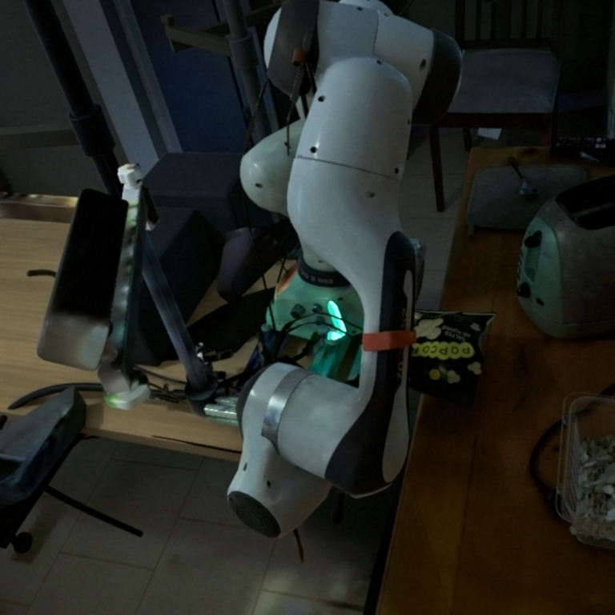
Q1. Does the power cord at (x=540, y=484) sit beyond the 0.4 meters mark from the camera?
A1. Yes.

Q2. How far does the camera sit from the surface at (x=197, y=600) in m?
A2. 1.83

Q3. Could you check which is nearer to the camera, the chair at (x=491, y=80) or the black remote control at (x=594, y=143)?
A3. black remote control

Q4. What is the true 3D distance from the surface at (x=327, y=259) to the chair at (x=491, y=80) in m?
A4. 2.12

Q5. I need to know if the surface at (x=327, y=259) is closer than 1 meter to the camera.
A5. Yes.

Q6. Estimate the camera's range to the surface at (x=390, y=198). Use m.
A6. 0.69

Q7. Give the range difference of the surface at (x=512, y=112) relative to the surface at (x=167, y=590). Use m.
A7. 0.61

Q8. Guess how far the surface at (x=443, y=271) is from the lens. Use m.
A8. 2.59

